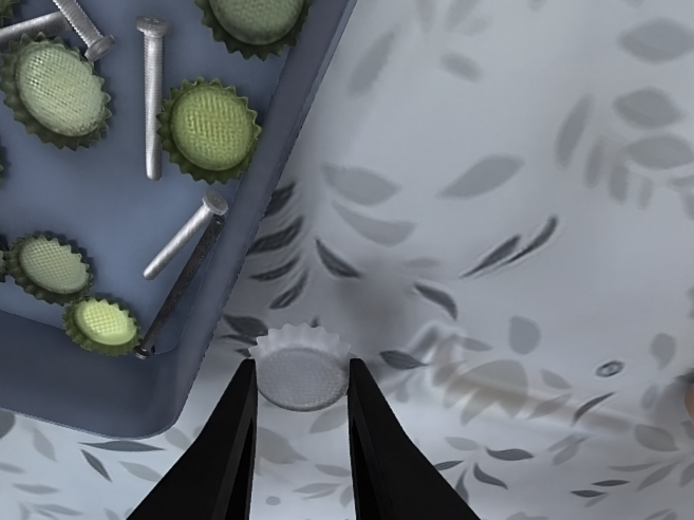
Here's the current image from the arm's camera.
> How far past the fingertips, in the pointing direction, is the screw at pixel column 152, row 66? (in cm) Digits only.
5.9
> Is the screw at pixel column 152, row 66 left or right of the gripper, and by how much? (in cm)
left: 4.2
